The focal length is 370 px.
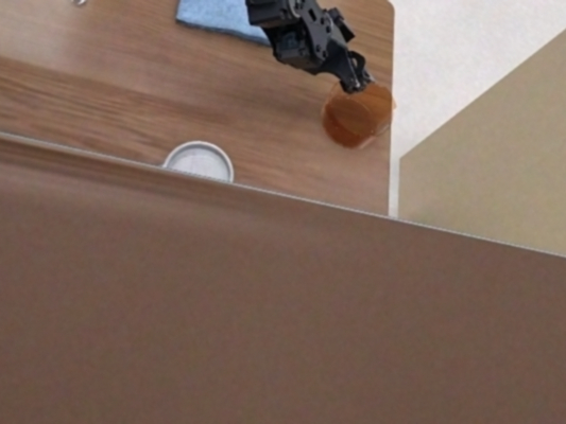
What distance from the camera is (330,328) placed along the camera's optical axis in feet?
0.965

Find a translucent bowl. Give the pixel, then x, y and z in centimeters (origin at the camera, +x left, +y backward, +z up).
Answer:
[341,111], at (-7.6, -48.4, 13.1)

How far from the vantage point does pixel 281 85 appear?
477mm

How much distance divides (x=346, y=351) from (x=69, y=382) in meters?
0.195

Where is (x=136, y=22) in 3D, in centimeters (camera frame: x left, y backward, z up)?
(17.7, -45.1, 22.9)

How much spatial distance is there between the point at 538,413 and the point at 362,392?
16.5cm

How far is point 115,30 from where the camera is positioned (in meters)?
0.441

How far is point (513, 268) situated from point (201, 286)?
292 mm

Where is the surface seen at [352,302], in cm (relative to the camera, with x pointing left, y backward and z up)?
(-5.7, -30.4, -7.5)

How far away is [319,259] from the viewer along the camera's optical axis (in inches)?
12.14

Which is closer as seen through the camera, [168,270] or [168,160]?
[168,270]

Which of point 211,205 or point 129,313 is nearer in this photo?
point 129,313

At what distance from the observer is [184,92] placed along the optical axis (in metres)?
0.440

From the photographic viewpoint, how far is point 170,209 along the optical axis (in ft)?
0.951

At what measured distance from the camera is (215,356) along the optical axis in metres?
0.267

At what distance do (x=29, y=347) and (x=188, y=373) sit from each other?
4.07 inches

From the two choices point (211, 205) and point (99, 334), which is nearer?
point (99, 334)

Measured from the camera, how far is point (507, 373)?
1.051 feet
